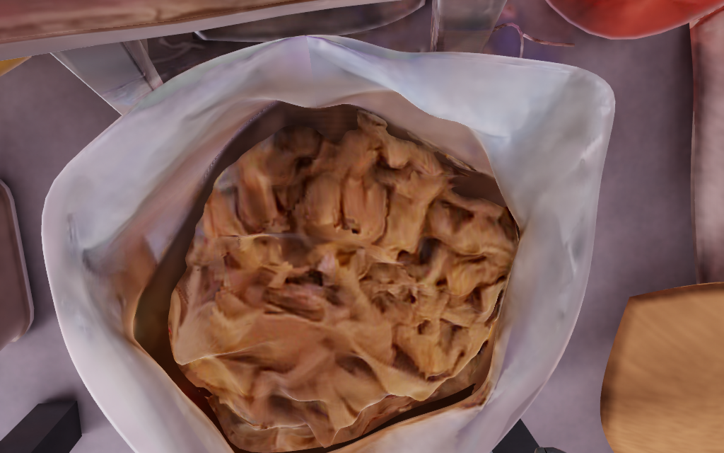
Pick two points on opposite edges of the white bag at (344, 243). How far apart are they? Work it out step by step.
Actual span ~ 33.4 cm
Endpoints: (42, 243), (593, 243)
Span in pixels = 593 - 42 = 551 px
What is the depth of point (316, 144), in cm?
46.1
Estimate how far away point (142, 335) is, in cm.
45.5
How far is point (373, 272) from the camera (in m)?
0.47
